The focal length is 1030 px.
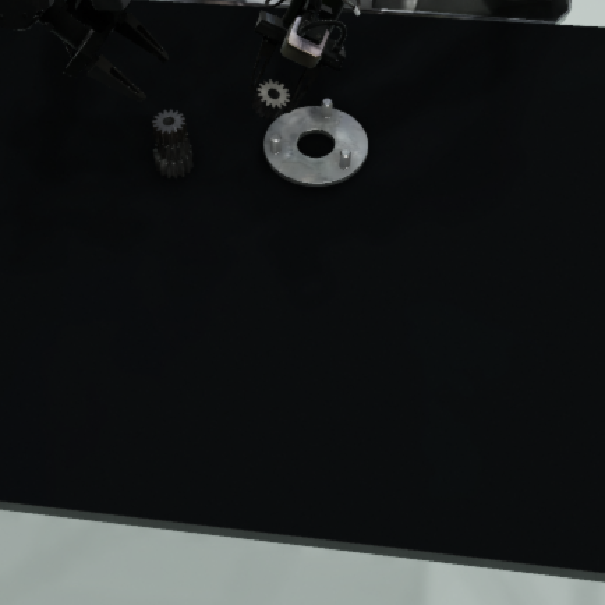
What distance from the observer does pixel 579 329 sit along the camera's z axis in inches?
47.33

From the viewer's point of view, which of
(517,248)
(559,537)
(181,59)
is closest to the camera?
(559,537)

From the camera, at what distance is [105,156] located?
1342mm

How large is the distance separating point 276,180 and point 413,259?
0.208 m

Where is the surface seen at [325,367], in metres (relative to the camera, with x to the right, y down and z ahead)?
(0.026, 0.073, 1.170)

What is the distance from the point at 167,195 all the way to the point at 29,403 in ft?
1.079

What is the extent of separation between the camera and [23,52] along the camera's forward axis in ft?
4.768

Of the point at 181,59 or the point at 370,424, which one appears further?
the point at 181,59

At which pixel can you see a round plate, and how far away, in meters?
[319,172], 1.319 meters

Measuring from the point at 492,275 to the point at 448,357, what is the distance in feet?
0.425

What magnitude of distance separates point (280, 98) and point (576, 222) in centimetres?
39.5

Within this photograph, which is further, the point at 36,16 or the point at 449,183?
the point at 449,183

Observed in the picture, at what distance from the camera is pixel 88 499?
42.40 inches

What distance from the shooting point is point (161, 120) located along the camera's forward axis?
126.7 cm

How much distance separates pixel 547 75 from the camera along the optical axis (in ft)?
4.691

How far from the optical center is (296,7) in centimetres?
115.0

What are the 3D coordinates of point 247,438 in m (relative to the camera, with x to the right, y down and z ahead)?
(-0.060, 0.147, 1.119)

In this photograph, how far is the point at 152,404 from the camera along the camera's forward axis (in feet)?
3.739
